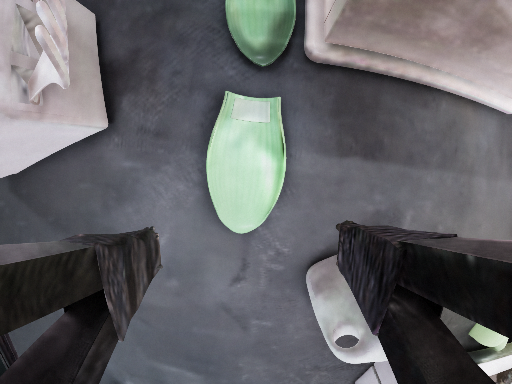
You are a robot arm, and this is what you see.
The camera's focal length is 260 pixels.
What distance is the husk leaf located at (x=239, y=169) from the camera at? In millimetres, please. Return JSON.

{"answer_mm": 123}

What distance is point (x=452, y=26) from the camera at? In millimetres, please. Return JSON.

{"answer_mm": 58}

What distance is point (x=4, y=147) from the camera at? In millimetres, please. Return JSON.

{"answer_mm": 71}

What distance is point (x=501, y=212) from the camera at? In millimetres, please. Return JSON.

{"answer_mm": 123}

lateral delta fingertips to the husk leaf located at (x=239, y=169)
In millimetres, please. Return JSON. Positive means right.

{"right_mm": -5}

For the gripper to line up with the husk leaf located at (x=239, y=169), what vertical move in the gripper's own frame is needed? In millimetres, please. Return JSON. Positive means down.

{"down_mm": -4}

Tell me the sideways distance I'd have to cover to line up with point (x=501, y=212). In millimetres, please. Return JSON. Positive means right.

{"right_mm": 173}

Which way to point (x=452, y=26) from the tool tip, left or right? Return JSON.

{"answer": "right"}

